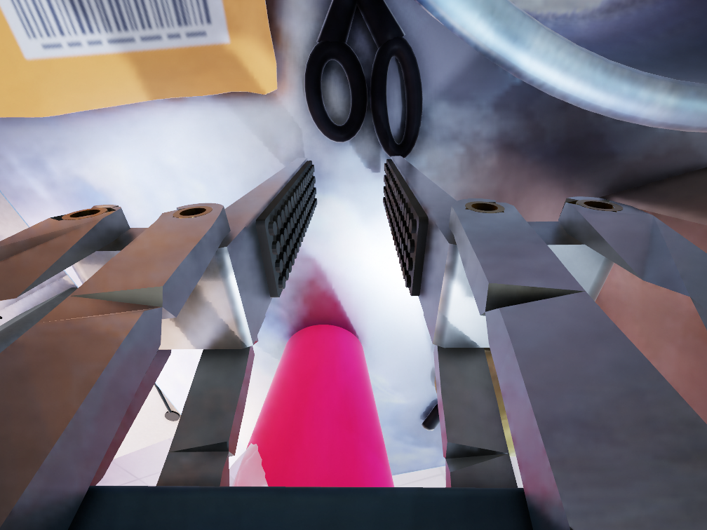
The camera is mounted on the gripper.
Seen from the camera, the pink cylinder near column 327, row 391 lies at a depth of 13.5 centimetres.
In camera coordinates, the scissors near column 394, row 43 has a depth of 11.5 centimetres.
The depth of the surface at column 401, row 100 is 13.2 centimetres.
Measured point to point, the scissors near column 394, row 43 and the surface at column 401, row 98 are 2.2 centimetres apart.
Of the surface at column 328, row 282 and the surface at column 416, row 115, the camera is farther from the surface at column 328, row 282.
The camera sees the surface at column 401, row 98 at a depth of 13.2 centimetres.
